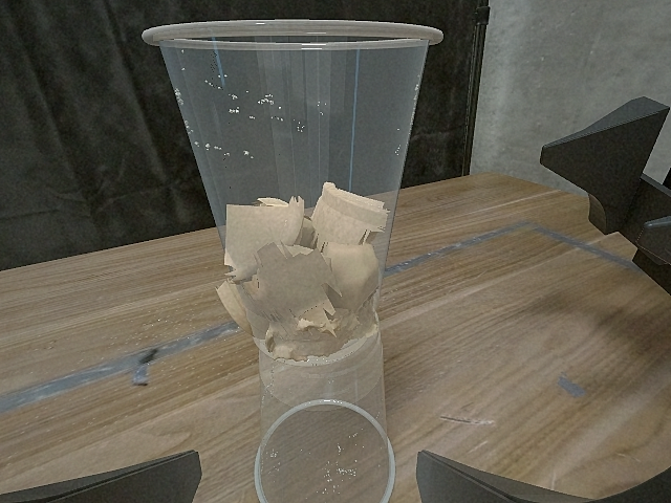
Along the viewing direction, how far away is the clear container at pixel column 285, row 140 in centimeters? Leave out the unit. 9.3
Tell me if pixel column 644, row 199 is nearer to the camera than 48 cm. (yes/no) yes
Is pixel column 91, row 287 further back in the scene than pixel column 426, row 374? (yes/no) yes
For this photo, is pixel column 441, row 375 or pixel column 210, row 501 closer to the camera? pixel column 210, row 501
